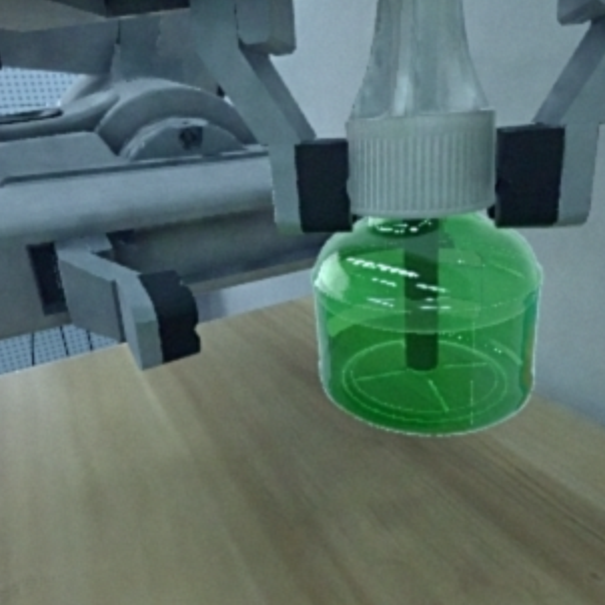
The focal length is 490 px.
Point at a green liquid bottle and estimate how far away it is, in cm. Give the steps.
Location: (415, 359)
Edge pixels: (316, 330), (536, 318)
Size in pixels = sqrt((536 - 316)^2 + (330 - 318)^2) = 220 px
True size: about 4.0 cm
Depth = focal length * true size / size in pixels = 490 * 4.0 / 220 = 8.9 cm
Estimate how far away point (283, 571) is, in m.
0.20
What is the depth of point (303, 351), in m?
0.38
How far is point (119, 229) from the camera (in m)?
0.14
